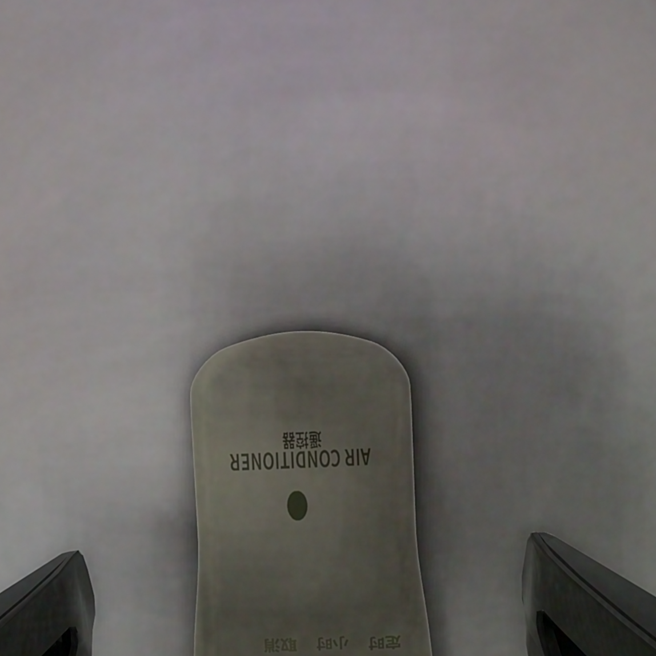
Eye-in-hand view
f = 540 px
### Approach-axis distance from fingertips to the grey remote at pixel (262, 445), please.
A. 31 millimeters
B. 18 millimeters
B. 18 millimeters

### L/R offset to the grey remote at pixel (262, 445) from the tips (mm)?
Left by 8 millimeters

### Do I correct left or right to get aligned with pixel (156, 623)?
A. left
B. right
A. left

